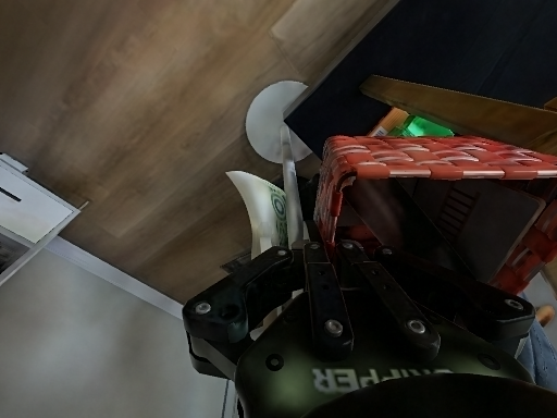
Quick one: depth of the sideboard at (32, 217)?
Answer: 1.098 m.
For my depth test, please say which of point (50, 349) and point (371, 388) is the farther object.
Answer: Point (50, 349).
Along the viewing direction, how far away is point (275, 367)?
Answer: 0.064 m.
How far does point (456, 124) lie from the point of view of this shot?
Answer: 0.310 m.
Camera distance of point (106, 173)?
Answer: 1.245 m.
Between the sideboard at (32, 217) and point (106, 173), what's the distance?
Answer: 0.363 m.
Find the real distance, not the image one, between point (371, 388) and point (50, 349).
Answer: 1.870 m.
i need the depth for point (184, 122)
Answer: 1.088 m.
